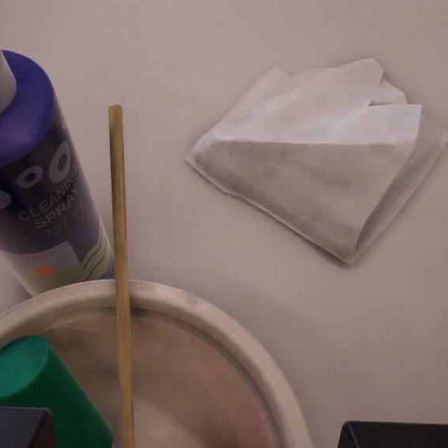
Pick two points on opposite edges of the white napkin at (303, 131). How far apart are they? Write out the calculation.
Real span ~ 12.3 cm
Edge pixels: (252, 85), (396, 213)
Span in the image = sqrt((396 - 252)**2 + (213 - 85)**2) = 193 px
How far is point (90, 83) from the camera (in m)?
0.366
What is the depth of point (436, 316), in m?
0.283
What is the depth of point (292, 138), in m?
0.317
